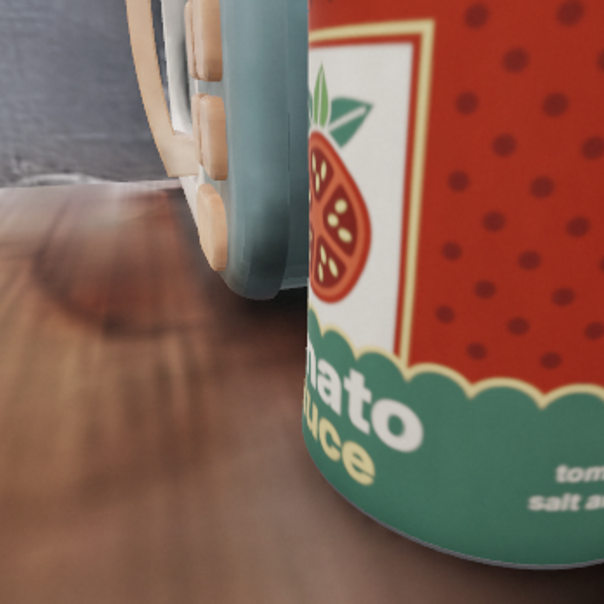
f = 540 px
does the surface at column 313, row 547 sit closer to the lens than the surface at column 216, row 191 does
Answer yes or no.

yes

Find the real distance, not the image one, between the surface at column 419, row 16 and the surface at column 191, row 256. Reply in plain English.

The real-world distance between the surface at column 419, row 16 and the surface at column 191, row 256 is approximately 14.7 cm.

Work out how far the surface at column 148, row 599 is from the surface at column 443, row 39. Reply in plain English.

The surface at column 148, row 599 and the surface at column 443, row 39 sit about 7.3 cm from each other.

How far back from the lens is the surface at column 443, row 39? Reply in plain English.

Seen from the camera, the surface at column 443, row 39 lies at a depth of 5.3 cm.

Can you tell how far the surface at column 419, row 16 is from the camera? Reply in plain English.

From where the picture was taken, the surface at column 419, row 16 is about 5.3 cm away.

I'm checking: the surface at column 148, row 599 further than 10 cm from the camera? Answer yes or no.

no

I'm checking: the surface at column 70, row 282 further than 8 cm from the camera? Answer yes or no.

yes

